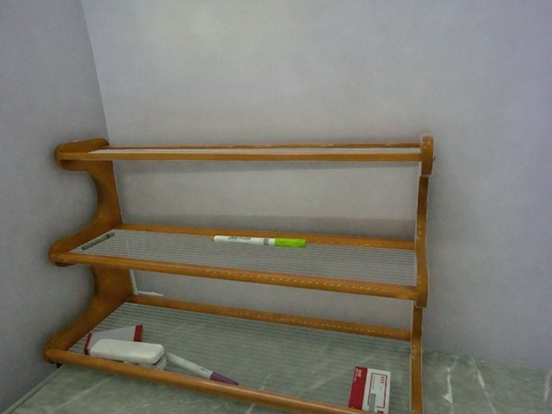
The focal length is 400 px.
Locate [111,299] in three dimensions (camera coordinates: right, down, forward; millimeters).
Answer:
(-278, 156, 674)

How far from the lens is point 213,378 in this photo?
504 mm

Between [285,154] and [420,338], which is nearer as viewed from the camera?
[285,154]

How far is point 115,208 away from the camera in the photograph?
67.3 centimetres

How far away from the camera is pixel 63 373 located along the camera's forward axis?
55.3 cm

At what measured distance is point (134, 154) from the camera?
0.518 m

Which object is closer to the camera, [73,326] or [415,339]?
[415,339]

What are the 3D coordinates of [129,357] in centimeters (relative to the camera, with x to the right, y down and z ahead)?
(-19.4, 19.9, 52.7)

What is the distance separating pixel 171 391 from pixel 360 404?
236 millimetres

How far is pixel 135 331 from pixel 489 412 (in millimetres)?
479

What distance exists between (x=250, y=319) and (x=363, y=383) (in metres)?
0.213

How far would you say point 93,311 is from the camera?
0.635m

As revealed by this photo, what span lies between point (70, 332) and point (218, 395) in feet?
0.867

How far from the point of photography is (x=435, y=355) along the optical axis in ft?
1.849

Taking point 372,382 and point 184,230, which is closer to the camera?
point 372,382

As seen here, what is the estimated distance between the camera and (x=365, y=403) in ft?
1.478

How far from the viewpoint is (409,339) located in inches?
22.11

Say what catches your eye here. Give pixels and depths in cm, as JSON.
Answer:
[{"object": "brown wooden rack", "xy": [311, 372], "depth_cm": 51.8}]
